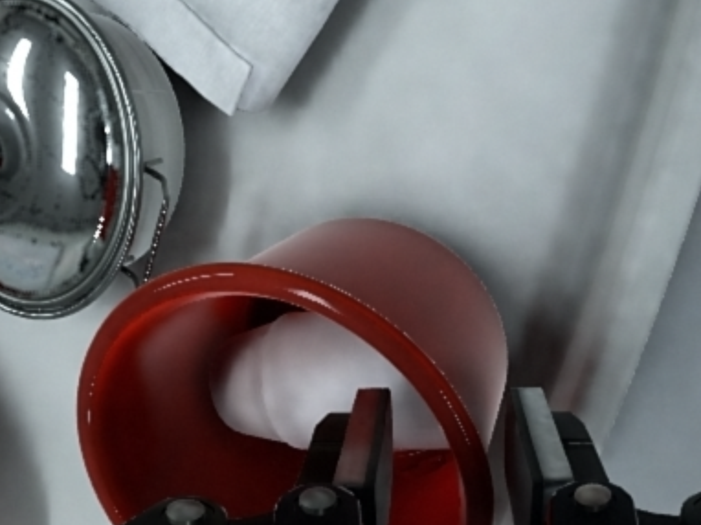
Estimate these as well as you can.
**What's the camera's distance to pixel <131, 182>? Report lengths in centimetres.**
The camera is 17.8 cm from pixel <131, 182>.

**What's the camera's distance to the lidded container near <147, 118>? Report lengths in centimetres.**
The camera is 18.6 cm from the lidded container near <147, 118>.

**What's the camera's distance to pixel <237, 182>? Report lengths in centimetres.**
The camera is 21.1 cm from pixel <237, 182>.

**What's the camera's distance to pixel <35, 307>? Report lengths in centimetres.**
The camera is 20.0 cm from pixel <35, 307>.

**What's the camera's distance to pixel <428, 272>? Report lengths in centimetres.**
The camera is 16.5 cm from pixel <428, 272>.

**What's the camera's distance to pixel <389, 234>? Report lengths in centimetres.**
The camera is 17.9 cm from pixel <389, 234>.

